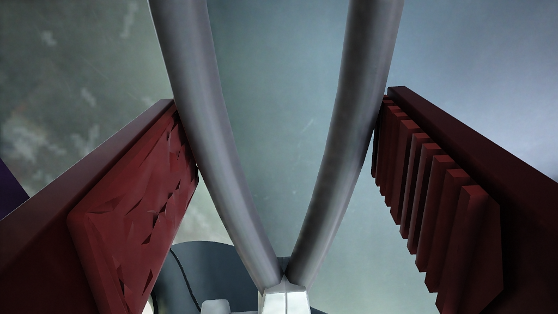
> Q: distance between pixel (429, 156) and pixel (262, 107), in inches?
around 12.4 inches
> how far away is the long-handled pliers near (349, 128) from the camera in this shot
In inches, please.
around 2.7 inches
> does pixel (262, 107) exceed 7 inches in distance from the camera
yes
